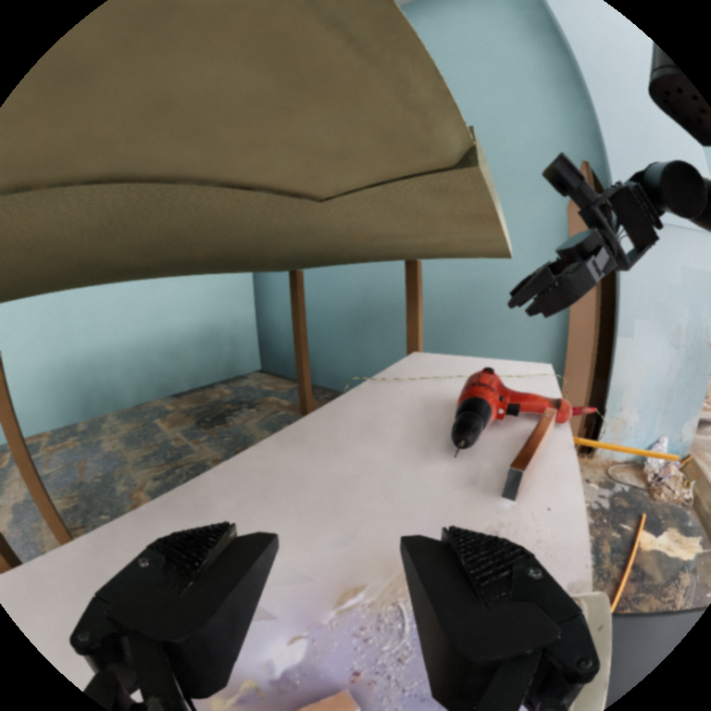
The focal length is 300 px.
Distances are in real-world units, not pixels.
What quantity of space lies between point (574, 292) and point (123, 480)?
5.525 ft

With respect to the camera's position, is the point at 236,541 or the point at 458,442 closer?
the point at 236,541

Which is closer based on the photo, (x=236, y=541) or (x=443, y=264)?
(x=236, y=541)

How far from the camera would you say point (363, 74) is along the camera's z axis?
0.338ft

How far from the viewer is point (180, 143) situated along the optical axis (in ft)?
0.469

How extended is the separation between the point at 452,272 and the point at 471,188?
1300 mm

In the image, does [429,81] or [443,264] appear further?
[443,264]

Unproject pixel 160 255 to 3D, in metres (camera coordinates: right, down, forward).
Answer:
(-0.434, -0.222, 0.541)

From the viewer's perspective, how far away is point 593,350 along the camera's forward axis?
103.8 cm

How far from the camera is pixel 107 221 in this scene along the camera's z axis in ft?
0.784

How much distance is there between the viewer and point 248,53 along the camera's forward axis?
0.251 ft

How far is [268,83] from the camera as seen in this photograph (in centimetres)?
10.3

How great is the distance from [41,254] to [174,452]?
138.0 centimetres

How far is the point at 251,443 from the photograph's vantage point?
57.98 inches

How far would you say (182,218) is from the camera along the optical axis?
1.019 ft

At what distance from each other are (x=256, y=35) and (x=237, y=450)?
1.578 meters

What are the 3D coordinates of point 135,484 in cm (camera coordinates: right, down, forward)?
(-101.4, 59.6, 102.5)
